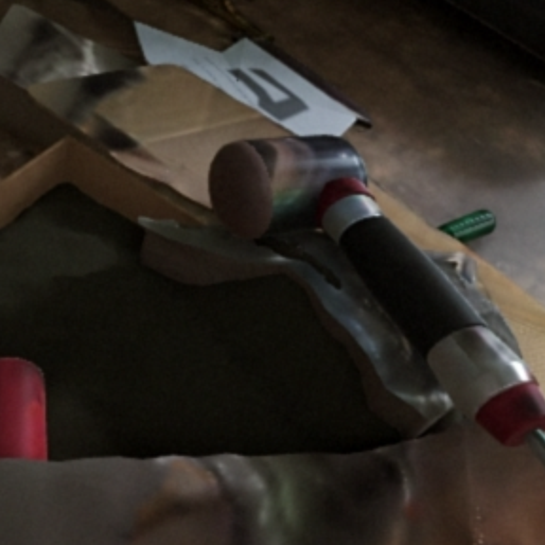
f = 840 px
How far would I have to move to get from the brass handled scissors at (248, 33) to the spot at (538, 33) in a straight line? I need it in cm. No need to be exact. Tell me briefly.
I get 35 cm.
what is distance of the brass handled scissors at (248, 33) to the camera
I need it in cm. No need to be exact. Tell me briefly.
Maybe 94 cm.
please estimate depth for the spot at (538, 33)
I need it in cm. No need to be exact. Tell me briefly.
Estimated at 98 cm.
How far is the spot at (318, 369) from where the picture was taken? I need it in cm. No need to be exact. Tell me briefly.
Close to 51 cm.
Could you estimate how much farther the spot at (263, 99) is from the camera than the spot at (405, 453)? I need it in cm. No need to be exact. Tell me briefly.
Roughly 36 cm.
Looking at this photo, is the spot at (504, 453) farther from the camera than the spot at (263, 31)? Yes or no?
No.
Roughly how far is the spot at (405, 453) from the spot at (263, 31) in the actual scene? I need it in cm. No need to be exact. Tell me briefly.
approx 61 cm
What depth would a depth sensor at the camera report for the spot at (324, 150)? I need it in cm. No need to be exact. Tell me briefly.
It's 52 cm away.
